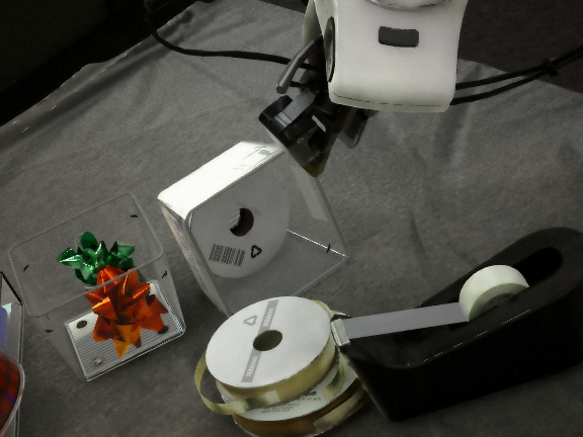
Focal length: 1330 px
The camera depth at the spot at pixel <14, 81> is 2.017 m.
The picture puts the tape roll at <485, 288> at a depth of 0.773 m.
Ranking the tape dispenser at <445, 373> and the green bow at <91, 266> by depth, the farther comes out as the green bow.
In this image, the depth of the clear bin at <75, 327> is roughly 0.887 m.
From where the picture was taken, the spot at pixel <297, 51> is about 1.223 m away.
